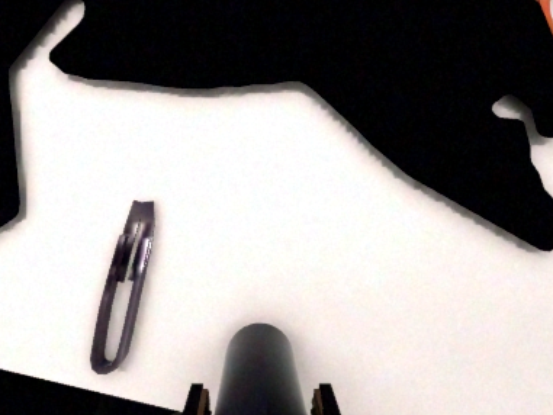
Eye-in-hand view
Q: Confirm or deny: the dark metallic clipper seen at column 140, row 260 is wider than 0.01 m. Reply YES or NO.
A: YES.
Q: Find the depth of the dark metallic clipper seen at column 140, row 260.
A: 17.6 cm.
